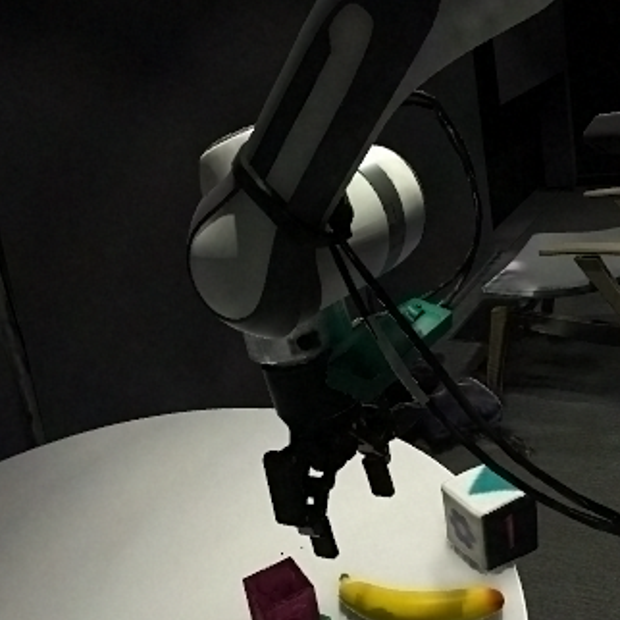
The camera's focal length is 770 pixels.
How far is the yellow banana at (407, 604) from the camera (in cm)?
78.5
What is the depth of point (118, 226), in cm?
175.2
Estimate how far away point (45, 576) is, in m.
0.982
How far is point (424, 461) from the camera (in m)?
1.074
